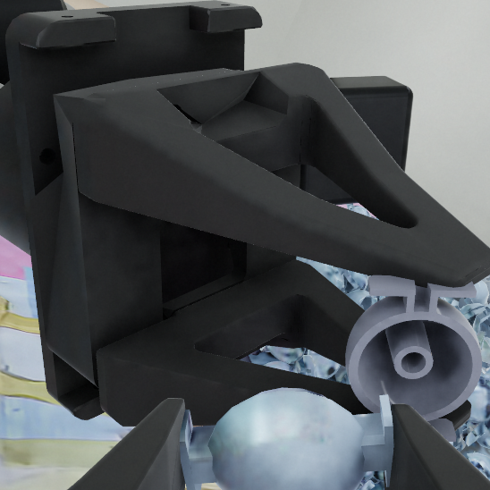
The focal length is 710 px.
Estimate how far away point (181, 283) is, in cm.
20.7
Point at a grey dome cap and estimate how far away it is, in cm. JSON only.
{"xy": [401, 345], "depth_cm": 12.8}
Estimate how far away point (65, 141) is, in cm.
14.9
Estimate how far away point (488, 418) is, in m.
0.371
